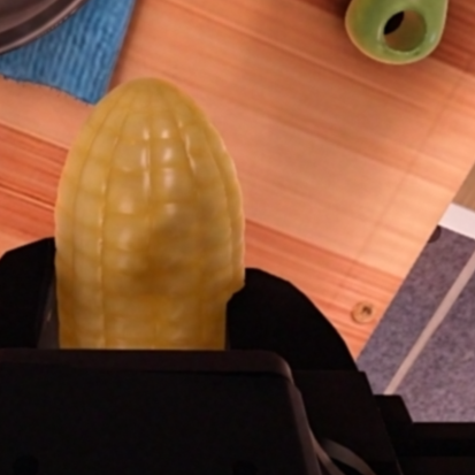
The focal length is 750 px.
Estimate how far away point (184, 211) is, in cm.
11.0
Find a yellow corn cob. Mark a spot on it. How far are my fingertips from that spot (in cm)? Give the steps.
Where the fingertips would meet: at (149, 303), depth: about 13.9 cm
Yellow corn cob: at (170, 163), depth: about 10.9 cm
Ahead = object depth - fingertip depth = 10.9 - 13.9 = -3.0 cm
Right of the fingertips: about 0.4 cm
Down from the fingertips: about -2.5 cm
Total distance = sqrt(ahead^2 + right^2 + down^2) = sqrt((-3.0)^2 + 0.4^2 + (-2.5)^2) = 3.9 cm
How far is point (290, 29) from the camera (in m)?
0.193
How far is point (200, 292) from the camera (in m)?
0.115
